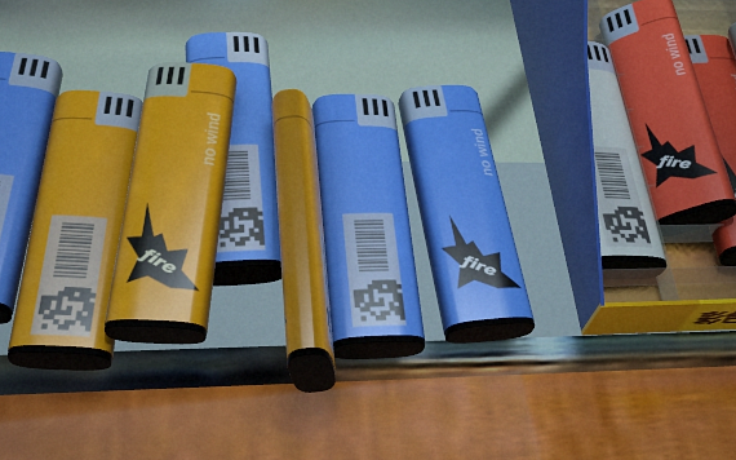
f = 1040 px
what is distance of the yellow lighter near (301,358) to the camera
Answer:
Roughly 0.249 meters.
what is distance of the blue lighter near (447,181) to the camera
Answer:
Roughly 0.295 meters.
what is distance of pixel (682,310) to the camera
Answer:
Roughly 0.278 meters.
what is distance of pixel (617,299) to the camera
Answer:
Roughly 0.292 meters.
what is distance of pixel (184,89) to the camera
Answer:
Roughly 0.288 meters.
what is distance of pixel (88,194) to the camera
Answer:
Roughly 0.278 meters.
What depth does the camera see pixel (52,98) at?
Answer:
Roughly 0.296 meters.
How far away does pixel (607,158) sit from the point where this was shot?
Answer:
Roughly 0.303 meters.
